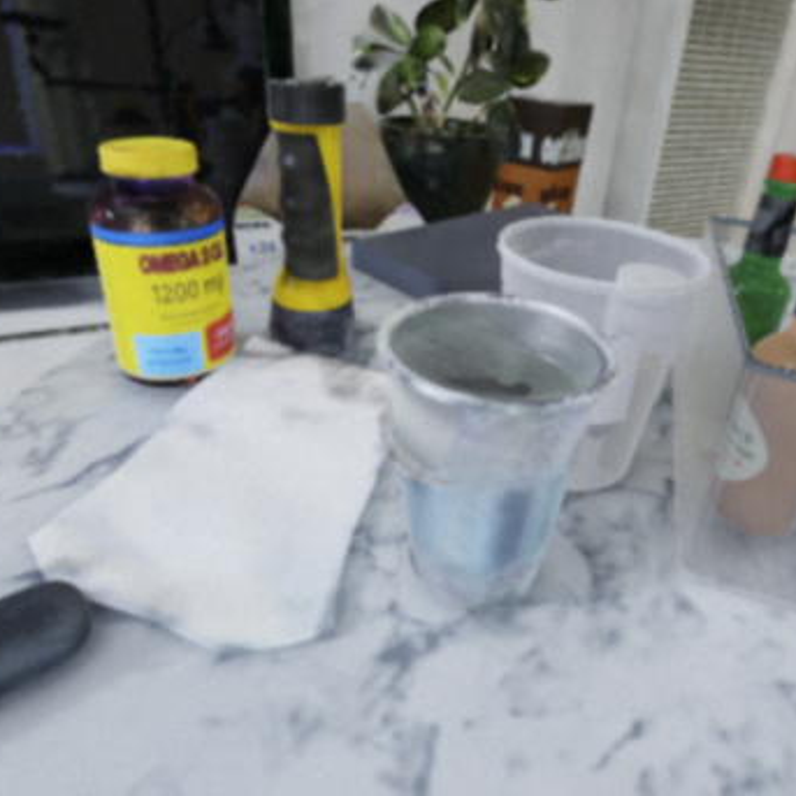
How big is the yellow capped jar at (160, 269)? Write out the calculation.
Physical size ≈ 14.0 cm
Edges: (152, 178), (172, 387)
Size in the image = √((172 - 152)² + (387 - 178)²) = 210 px
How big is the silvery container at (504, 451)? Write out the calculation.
Physical size ≈ 13.4 cm
Edges: (410, 557), (520, 297)
Size in the image = √((520 - 410)² + (557 - 297)²) = 282 px
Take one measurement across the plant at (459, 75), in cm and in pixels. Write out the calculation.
Physical size ≈ 25.0 cm
Edges: (376, 99), (543, 51)
Size in the image = √((543 - 376)² + (99 - 51)²) = 174 px
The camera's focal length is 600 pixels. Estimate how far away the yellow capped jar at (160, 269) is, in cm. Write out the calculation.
Depth = focal length × physical size / size in the image = 600 × 14.0 / 210 = 40.0 cm
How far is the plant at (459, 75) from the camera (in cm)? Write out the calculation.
Depth = focal length × physical size / size in the image = 600 × 25.0 / 174 = 86.2 cm
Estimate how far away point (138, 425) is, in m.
0.384
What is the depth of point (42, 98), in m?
0.745
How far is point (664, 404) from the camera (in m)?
0.453
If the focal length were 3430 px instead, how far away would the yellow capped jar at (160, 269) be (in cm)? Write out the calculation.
Depth = focal length × physical size / size in the image = 3430 × 14.0 / 210 = 228.7 cm
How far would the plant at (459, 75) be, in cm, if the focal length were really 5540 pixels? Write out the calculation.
Depth = focal length × physical size / size in the image = 5540 × 25.0 / 174 = 796.0 cm
